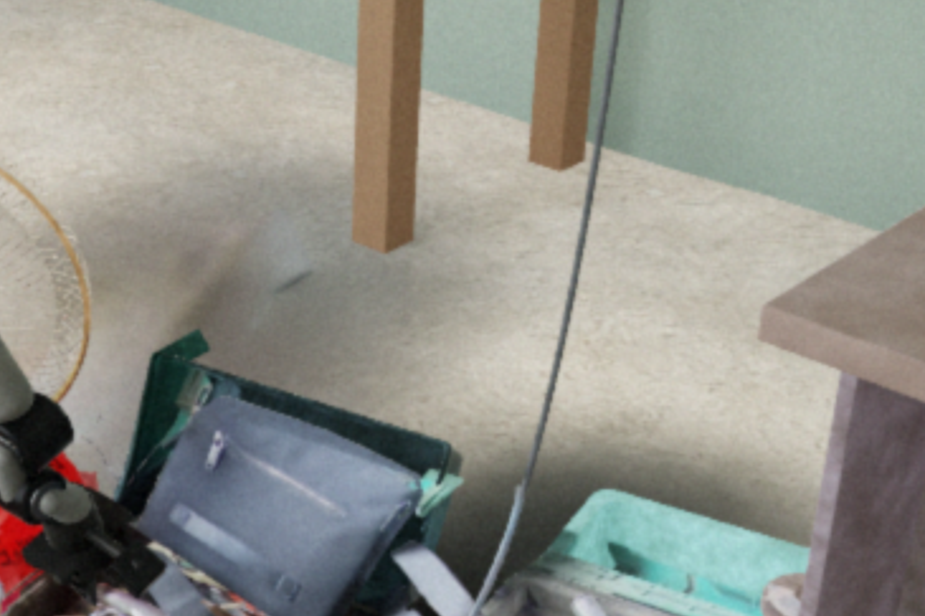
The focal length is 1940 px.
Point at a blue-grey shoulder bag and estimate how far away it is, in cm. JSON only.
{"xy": [234, 523], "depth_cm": 198.1}
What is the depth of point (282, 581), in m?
1.94
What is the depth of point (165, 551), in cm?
202.7
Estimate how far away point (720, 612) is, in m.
1.96
